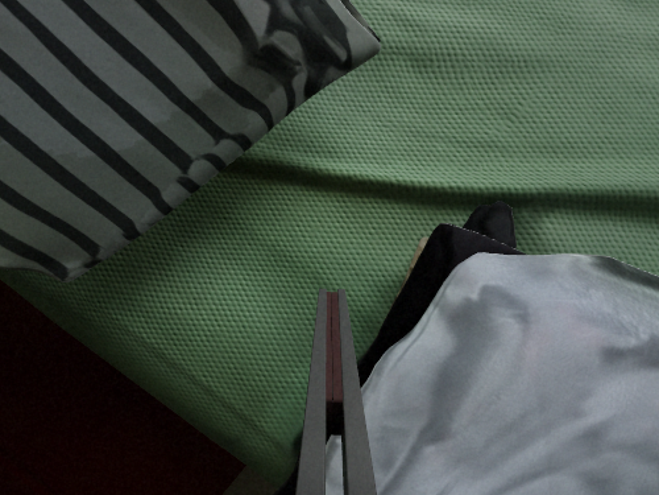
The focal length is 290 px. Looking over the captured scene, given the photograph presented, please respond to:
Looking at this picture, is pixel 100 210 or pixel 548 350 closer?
pixel 548 350

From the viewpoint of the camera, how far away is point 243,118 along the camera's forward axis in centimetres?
21.4

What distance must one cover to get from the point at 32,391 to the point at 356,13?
752mm

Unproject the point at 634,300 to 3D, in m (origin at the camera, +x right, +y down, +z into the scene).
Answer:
(0.209, 0.036, 0.195)

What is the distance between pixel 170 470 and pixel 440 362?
1.856 ft

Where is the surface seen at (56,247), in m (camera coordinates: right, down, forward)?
(-0.204, 0.000, 0.212)

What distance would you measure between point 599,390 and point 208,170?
0.315 m

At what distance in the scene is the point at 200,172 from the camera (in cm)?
22.2

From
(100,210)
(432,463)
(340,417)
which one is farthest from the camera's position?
(100,210)

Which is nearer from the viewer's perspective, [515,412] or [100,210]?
[515,412]

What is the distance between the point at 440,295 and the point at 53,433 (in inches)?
27.55

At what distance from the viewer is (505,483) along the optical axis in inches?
7.56

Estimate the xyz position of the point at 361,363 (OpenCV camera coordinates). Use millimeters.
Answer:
(27, 96, 236)

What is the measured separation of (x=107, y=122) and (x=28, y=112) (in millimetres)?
44

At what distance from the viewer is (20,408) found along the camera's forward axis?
1.637ft

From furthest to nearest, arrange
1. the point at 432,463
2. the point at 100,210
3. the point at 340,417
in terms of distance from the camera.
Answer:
the point at 100,210, the point at 432,463, the point at 340,417

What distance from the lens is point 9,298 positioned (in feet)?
1.658

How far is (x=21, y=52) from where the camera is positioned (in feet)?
0.583

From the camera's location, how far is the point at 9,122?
0.184 m

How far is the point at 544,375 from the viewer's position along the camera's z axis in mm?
189

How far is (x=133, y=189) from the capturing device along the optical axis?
8.37 inches

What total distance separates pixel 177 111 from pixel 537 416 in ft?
1.060
